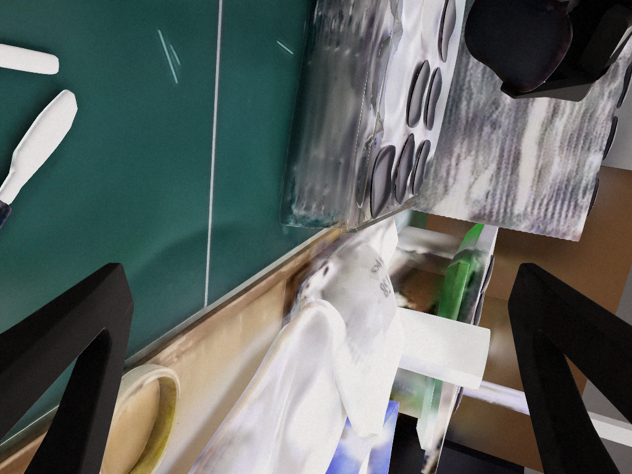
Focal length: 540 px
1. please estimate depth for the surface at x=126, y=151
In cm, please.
32.0
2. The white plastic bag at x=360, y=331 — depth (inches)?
24.4
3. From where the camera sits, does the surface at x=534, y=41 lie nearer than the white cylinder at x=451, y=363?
yep
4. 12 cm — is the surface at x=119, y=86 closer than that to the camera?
nope
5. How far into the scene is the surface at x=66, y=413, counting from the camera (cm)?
10.6
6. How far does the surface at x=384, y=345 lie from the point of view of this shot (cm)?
65.0
